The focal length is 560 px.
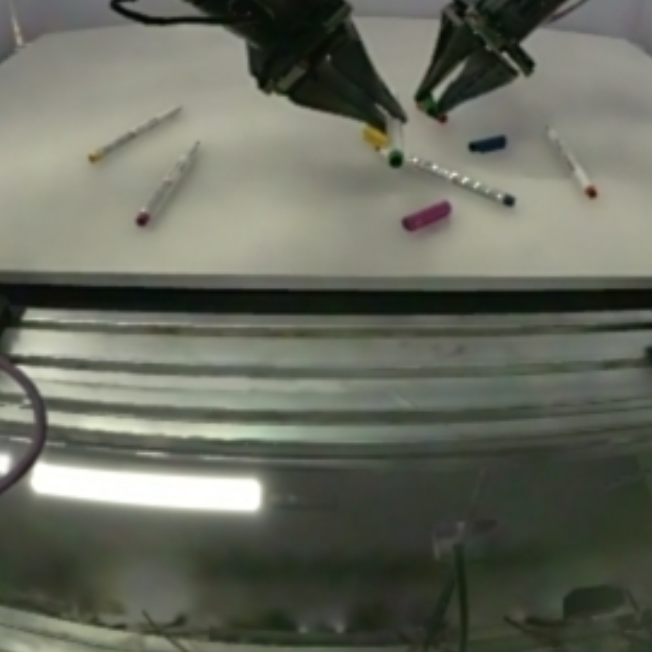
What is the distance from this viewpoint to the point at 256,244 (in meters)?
0.383

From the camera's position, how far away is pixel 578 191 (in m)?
0.440

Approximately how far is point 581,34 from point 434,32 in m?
0.303

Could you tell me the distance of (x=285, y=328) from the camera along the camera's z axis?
1.066 feet

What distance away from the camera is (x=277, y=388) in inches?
11.48

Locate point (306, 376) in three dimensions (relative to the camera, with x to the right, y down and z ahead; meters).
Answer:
(-0.010, 0.028, 0.309)

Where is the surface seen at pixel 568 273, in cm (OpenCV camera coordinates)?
(16.6, -3.3, 36.1)

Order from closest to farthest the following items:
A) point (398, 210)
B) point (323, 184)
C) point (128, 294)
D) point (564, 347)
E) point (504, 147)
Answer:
point (564, 347)
point (128, 294)
point (398, 210)
point (323, 184)
point (504, 147)

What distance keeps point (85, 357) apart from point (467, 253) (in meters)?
0.255

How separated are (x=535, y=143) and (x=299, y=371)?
35.6cm

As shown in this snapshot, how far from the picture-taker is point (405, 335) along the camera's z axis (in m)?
0.330

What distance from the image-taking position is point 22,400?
0.275 m

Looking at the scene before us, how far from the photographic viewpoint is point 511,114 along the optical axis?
0.555 m

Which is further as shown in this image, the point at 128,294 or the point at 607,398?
the point at 128,294

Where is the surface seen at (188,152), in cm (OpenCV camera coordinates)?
(-12.0, -14.9, 46.4)

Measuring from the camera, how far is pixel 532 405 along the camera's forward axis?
0.282 metres

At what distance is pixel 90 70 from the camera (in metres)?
0.674

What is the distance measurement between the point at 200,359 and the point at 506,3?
14.99 inches

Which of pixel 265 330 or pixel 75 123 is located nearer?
pixel 265 330

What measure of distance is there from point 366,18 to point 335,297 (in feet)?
2.268

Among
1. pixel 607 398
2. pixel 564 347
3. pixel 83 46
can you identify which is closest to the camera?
pixel 607 398

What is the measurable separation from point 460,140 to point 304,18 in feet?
0.804

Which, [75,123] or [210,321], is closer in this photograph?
[210,321]
